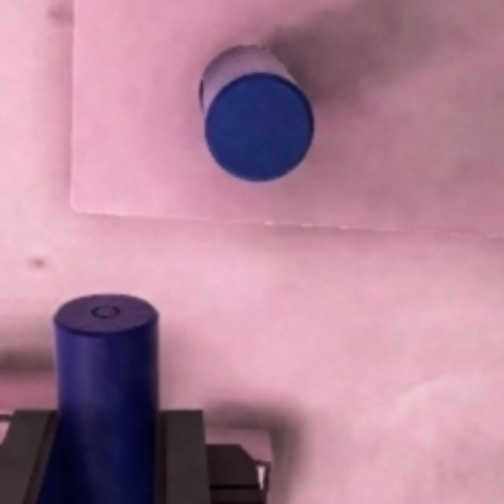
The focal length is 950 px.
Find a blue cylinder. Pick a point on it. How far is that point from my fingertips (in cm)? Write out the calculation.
Where the fingertips would meet: at (108, 492), depth ≈ 13.3 cm
Blue cylinder: at (244, 131), depth ≈ 13.4 cm
Ahead = object depth - fingertip depth = 13.4 - 13.3 = 0.1 cm
Right of the fingertips ≈ 1.9 cm
Down from the fingertips ≈ -5.1 cm
Distance = √(ahead² + right² + down²) = √(0.1² + 1.9² + (-5.1)²) = 5.4 cm
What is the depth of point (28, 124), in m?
0.183
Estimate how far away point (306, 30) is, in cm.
16.2
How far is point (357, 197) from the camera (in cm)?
17.2
